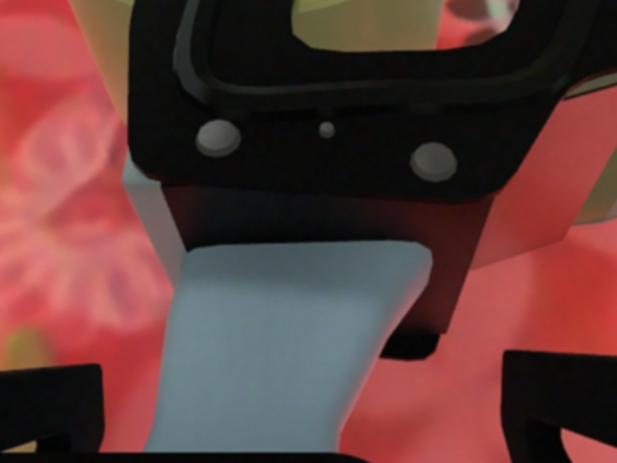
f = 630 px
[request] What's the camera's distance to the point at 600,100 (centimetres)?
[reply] 11.5 centimeters.
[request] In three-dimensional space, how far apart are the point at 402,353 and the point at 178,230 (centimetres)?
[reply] 6.8 centimeters.
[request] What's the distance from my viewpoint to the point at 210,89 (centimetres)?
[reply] 10.7 centimeters.
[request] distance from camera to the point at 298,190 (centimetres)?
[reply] 10.0 centimeters.
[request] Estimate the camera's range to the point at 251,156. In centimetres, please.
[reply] 10.3 centimeters.
